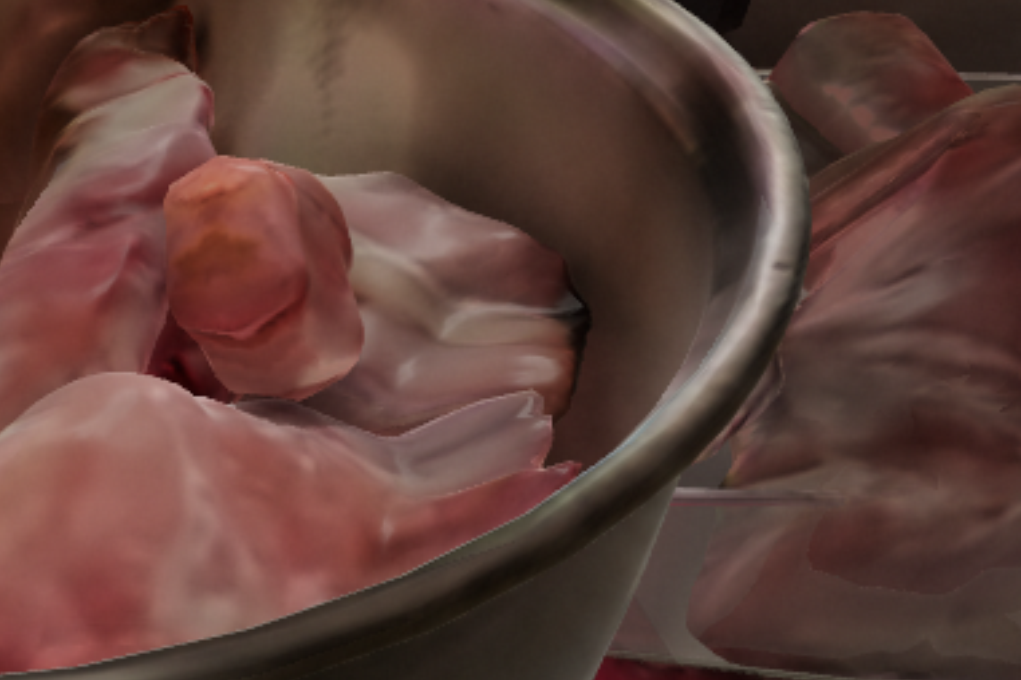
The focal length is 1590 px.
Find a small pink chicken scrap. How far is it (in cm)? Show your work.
Location: (226, 247)
Opposite edges: (244, 158), (277, 395)
Size in the image = √((277 − 244)² + (395 − 158)²) = 239 px
True size ≈ 2.9 cm
Depth = focal length × true size / size in the image = 1590 × 2.9 / 239 = 19.3 cm
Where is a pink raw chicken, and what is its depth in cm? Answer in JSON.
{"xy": [952, 325], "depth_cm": 31.9}
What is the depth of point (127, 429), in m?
0.168
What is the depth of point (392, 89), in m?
0.246
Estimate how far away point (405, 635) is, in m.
0.117
